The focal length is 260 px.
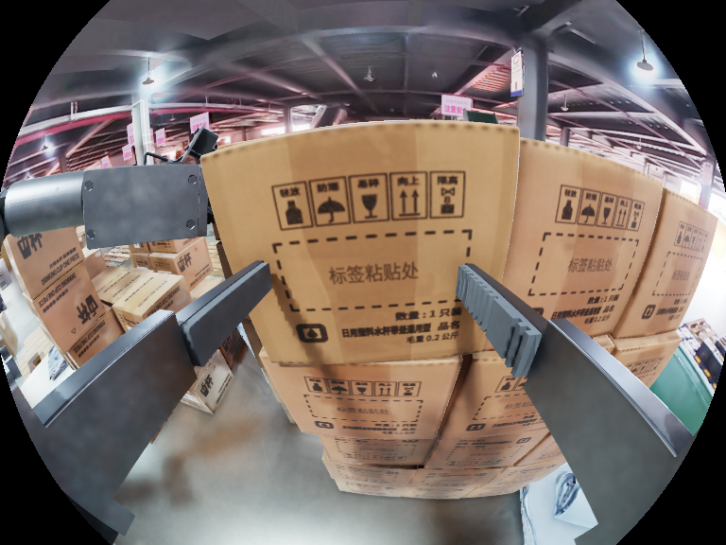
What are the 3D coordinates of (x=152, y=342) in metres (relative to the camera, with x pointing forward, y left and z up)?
(0.039, 0.043, -0.014)

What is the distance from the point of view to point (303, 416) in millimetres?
189

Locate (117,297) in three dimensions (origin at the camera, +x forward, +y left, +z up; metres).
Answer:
(0.381, 0.544, -0.056)

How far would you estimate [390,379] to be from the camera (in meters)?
0.149

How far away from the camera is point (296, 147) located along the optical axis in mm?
82

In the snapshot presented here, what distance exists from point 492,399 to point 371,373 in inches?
3.81

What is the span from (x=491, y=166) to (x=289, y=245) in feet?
0.283

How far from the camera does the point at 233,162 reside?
0.275 ft

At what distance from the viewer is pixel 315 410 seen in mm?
180

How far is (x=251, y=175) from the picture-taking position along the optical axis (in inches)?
3.43

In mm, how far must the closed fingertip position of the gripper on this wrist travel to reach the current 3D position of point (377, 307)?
24

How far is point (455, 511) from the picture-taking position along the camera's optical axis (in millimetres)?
340

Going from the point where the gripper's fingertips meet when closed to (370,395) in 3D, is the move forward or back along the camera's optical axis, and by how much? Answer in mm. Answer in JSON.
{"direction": "forward", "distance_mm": 60}

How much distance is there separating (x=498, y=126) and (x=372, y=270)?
0.078 meters

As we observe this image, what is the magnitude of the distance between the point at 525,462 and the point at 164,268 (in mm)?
886

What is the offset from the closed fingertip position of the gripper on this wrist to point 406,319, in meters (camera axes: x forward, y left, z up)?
(0.021, -0.021, -0.021)

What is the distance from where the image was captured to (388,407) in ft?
0.549

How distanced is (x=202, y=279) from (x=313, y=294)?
725 millimetres

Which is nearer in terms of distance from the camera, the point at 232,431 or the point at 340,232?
the point at 340,232

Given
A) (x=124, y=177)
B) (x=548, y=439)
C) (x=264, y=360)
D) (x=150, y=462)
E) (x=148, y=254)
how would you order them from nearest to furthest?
(x=124, y=177) < (x=264, y=360) < (x=548, y=439) < (x=150, y=462) < (x=148, y=254)

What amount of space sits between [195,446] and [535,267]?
751 millimetres

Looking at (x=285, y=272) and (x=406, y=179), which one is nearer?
(x=406, y=179)

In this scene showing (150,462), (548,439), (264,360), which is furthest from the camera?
(150,462)

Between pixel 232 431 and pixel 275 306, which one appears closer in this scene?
pixel 275 306

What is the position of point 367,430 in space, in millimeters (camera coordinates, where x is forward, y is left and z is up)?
(192, -4, -135)

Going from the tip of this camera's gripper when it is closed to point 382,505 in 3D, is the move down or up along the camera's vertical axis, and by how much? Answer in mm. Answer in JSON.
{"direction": "down", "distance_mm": 475}

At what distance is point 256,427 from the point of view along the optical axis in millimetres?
525
